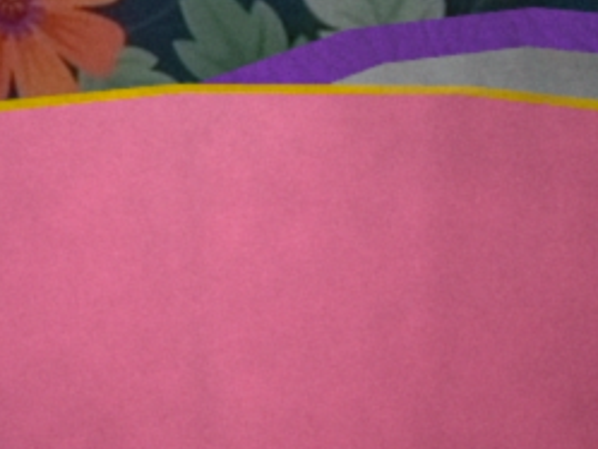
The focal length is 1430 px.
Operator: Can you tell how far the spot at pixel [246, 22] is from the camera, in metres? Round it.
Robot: 0.51 metres
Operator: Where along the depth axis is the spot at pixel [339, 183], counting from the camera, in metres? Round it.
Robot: 0.12 metres
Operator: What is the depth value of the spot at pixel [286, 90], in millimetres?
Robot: 118 millimetres
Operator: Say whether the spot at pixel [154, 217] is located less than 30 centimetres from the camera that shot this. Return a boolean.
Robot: true
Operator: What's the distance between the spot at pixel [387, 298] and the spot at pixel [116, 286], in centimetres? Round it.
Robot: 2 centimetres
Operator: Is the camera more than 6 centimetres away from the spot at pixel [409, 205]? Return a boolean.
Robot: true
